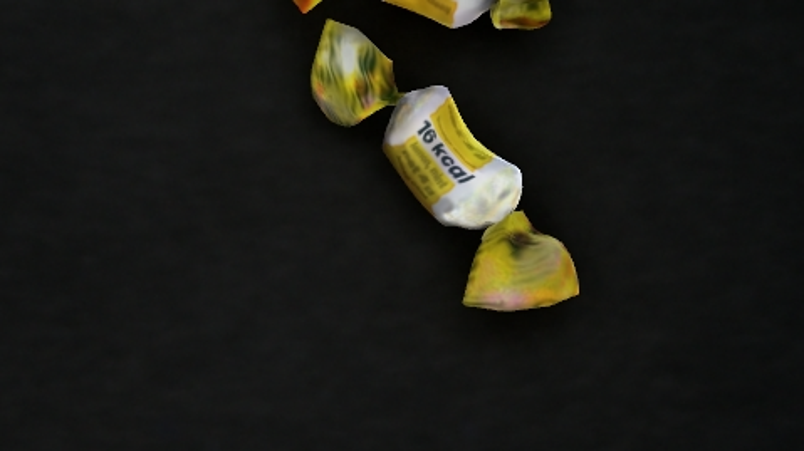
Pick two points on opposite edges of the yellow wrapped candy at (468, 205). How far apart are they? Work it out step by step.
Real span: about 5.9 cm
Opposite edges: (333, 20), (542, 306)
Span in pixels = sqrt((542 - 333)^2 + (306 - 20)^2) = 354 px
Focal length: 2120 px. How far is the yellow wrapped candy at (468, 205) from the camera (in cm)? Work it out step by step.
Distance = focal length * real span / span in pixels = 2120 * 5.9 / 354 = 35.3 cm
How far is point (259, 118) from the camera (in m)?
0.357
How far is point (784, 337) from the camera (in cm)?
35.6
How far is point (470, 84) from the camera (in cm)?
35.9
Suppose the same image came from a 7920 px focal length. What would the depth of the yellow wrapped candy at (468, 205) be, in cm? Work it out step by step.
Distance = focal length * real span / span in pixels = 7920 * 5.9 / 354 = 132.0 cm
